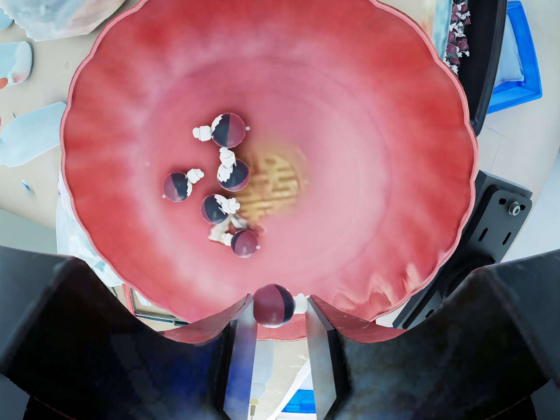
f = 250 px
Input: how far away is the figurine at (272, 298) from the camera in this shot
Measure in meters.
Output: 0.101 meters.
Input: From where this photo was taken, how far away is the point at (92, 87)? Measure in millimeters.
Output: 93 millimeters.
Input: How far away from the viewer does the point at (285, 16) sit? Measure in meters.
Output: 0.085 meters.
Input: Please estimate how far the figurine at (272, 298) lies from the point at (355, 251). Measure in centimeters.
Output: 10.2 centimeters.
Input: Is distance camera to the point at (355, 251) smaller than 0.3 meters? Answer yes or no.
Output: Yes.
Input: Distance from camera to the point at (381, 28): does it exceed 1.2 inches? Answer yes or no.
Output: Yes.
